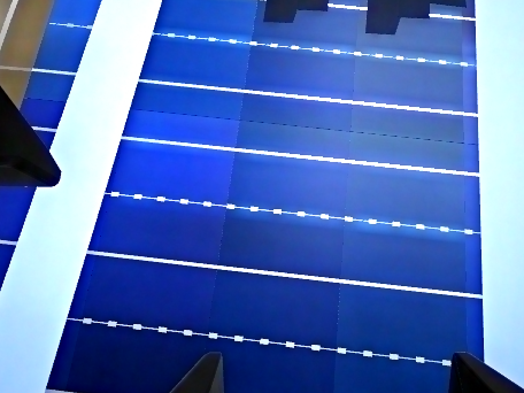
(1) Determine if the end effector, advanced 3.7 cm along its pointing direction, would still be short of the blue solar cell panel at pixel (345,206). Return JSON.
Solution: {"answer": true}
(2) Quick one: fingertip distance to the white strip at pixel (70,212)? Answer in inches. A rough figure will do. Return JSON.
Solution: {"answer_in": 4}
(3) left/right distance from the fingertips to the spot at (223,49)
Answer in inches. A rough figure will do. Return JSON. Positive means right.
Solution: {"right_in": -1}
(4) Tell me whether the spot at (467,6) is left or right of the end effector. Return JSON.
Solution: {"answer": "right"}
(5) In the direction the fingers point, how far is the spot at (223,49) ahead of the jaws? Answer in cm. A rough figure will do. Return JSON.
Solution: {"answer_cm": 10}
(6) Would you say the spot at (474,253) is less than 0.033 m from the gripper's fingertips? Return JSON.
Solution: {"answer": false}
